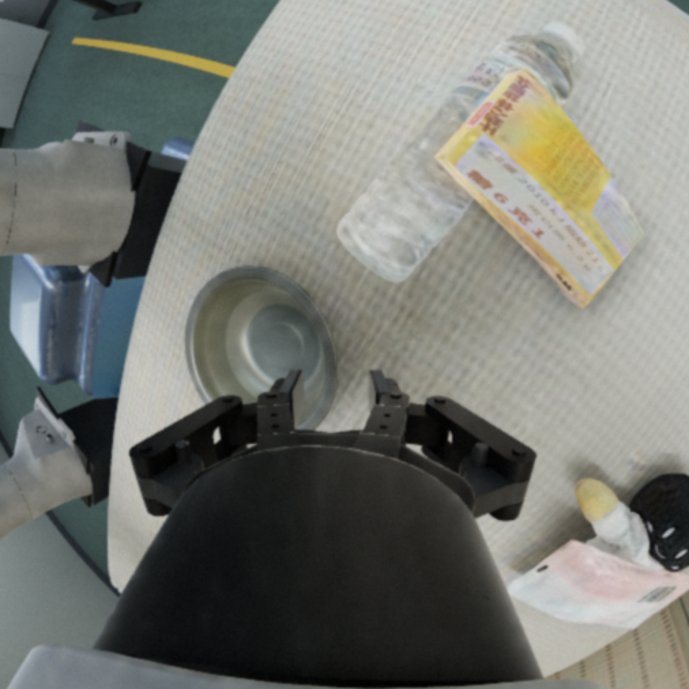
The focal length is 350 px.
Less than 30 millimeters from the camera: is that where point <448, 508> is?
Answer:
No
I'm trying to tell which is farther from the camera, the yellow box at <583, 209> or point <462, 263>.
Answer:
Of the two, the yellow box at <583, 209> and point <462, 263>, the farther is point <462, 263>.
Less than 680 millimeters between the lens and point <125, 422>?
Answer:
Yes
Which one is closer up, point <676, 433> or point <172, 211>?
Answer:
For point <676, 433> versus point <172, 211>, closer to the camera is point <676, 433>.
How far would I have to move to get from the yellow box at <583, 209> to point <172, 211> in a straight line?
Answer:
The actual distance between the yellow box at <583, 209> and point <172, 211> is close to 345 millimeters.
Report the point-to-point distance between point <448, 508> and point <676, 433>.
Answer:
Going straight from point <448, 508> to point <676, 433> covers 293 millimeters.
